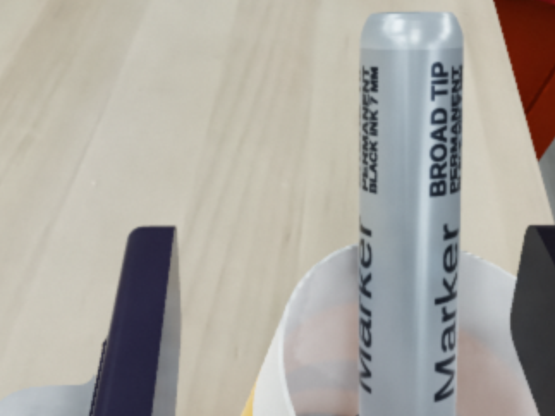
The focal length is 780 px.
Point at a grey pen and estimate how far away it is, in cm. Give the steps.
Pixel: (402, 224)
Edges: (359, 232), (460, 232)
Size in pixels = 460 - 359 = 101 px
Real size ≈ 2.0 cm
Distance = focal length · real size / size in pixels = 780 · 2.0 / 101 = 15.4 cm
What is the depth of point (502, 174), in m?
0.345
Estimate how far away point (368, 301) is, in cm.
16.0
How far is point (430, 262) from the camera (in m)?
0.153
